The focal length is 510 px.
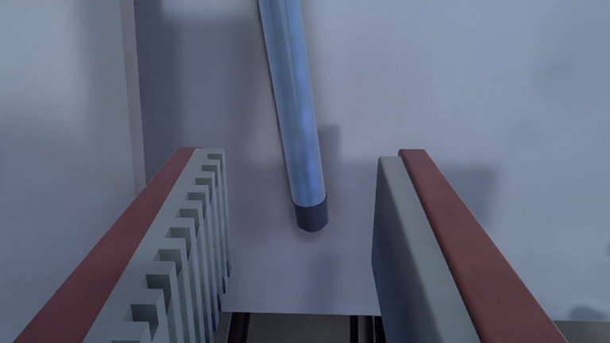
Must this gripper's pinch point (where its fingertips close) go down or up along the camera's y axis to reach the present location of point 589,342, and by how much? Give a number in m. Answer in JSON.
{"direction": "down", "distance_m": 0.278}

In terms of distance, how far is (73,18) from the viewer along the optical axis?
70 mm

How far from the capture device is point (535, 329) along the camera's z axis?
0.124ft

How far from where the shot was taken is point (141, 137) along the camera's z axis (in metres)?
0.08

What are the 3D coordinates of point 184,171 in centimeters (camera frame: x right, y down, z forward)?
(-1.5, 0.0, 6.3)

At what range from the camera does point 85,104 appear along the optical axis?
0.08 m

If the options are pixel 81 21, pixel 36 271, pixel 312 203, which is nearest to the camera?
pixel 81 21

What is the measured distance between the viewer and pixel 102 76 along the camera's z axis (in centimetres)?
7.4

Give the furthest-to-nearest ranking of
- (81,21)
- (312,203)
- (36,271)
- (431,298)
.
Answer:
(312,203)
(36,271)
(81,21)
(431,298)

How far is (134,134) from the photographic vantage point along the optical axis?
80 mm

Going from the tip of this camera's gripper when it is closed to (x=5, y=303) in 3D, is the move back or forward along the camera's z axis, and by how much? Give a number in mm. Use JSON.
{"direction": "forward", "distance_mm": 22}

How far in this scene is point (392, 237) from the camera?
0.06 meters

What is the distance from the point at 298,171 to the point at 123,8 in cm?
6.1

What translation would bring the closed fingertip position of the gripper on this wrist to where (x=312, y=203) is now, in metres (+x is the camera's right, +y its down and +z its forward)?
(0.002, 0.002, 0.051)

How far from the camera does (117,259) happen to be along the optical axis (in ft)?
0.15

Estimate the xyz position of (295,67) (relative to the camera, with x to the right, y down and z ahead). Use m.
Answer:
(-0.002, -0.022, 0.110)

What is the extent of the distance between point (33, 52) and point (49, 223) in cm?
3.0

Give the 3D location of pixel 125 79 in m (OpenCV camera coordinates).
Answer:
(-0.026, -0.013, 0.074)

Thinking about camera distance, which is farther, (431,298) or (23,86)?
(23,86)

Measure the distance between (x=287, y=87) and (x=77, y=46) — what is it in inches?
1.91

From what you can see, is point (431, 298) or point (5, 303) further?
point (5, 303)

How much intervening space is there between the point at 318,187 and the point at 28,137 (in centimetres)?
6.6

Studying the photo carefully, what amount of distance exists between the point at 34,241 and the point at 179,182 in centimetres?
4.5

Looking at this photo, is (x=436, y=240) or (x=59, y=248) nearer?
(x=436, y=240)

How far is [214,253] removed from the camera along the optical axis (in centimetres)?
6.6

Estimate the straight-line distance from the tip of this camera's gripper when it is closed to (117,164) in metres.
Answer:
0.03

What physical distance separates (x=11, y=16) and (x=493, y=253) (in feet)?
0.23
